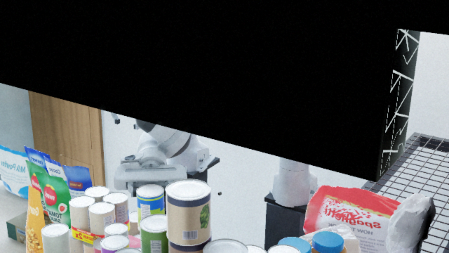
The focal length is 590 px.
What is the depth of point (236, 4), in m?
0.93
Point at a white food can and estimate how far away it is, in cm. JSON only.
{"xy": [84, 223], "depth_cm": 173.8}
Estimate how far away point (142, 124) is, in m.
1.67
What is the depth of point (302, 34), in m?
0.99
